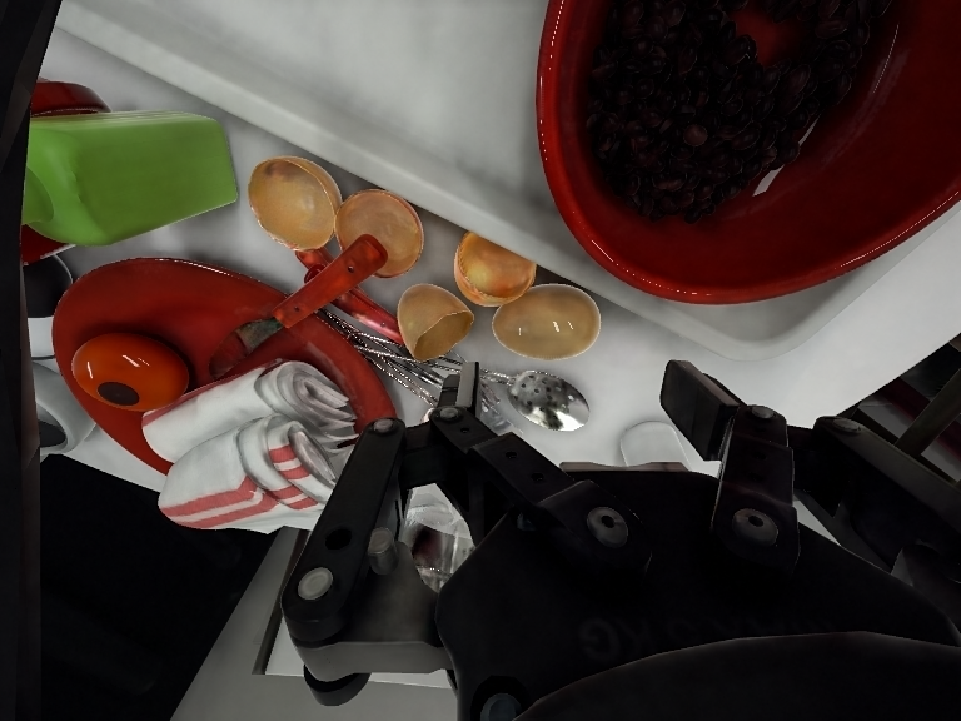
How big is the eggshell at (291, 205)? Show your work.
True size ≈ 4.7 cm
Endpoints: (282, 245), (303, 159)
Size in pixels = √((303 − 282)² + (245 − 159)²) = 89 px
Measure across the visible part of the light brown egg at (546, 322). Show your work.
True size ≈ 6.1 cm
Endpoints: (492, 322), (600, 322)
Size in pixels = 600 − 492 = 108 px
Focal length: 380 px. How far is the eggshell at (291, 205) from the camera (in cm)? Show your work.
Depth = focal length × true size ÷ size in pixels = 380 × 4.7 ÷ 89 = 20.1 cm
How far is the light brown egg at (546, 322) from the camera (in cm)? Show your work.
Depth = focal length × true size ÷ size in pixels = 380 × 6.1 ÷ 108 = 21.5 cm
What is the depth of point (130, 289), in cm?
24.3
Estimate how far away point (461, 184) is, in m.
0.188
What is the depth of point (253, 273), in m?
0.250
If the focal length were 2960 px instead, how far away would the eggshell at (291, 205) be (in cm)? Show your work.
Depth = focal length × true size ÷ size in pixels = 2960 × 4.7 ÷ 89 = 156.3 cm
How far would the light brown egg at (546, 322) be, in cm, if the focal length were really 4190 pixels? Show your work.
Depth = focal length × true size ÷ size in pixels = 4190 × 6.1 ÷ 108 = 236.7 cm
